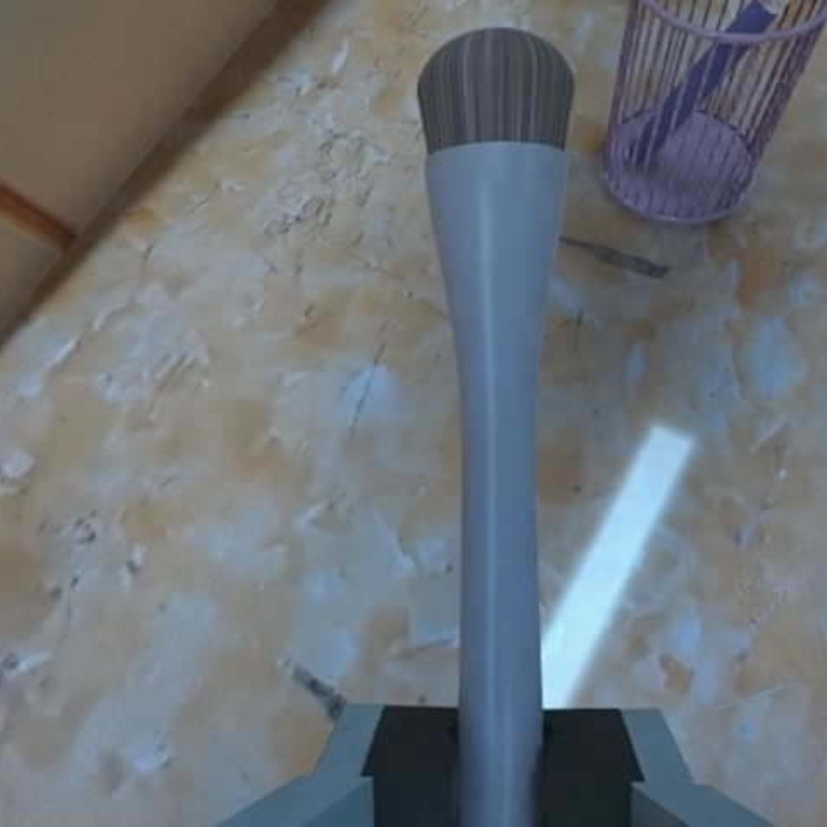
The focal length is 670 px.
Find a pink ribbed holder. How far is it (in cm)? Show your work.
Location: (691, 186)
Opposite edges: (615, 84), (780, 117)
Size in the image = sqrt((780 - 615)^2 + (117 - 84)^2) = 168 px
Physical size: about 7.6 cm
Distance from the camera = focal length * physical size / size in the image = 670 * 7.6 / 168 = 30.3 cm
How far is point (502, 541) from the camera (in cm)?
7.3
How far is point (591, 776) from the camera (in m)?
0.068
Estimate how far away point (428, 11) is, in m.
0.399
